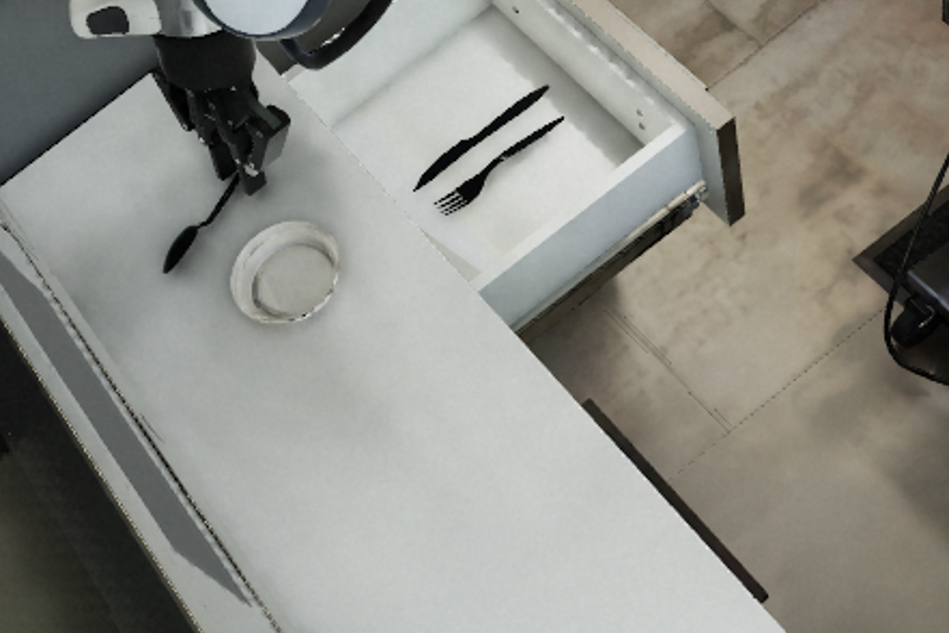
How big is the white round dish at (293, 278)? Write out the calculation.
Actual size ~ 8.8 cm
Edges: (232, 272), (340, 272)
Size in the image = 340 - 232 = 108 px
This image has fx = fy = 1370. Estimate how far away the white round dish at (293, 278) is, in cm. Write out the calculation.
Distance from the camera = focal length * actual size / size in the image = 1370 * 8.8 / 108 = 111.6 cm
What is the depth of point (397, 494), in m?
1.011
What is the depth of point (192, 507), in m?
0.951
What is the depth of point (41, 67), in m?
1.197
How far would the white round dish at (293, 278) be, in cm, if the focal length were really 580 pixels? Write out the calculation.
Distance from the camera = focal length * actual size / size in the image = 580 * 8.8 / 108 = 47.3 cm
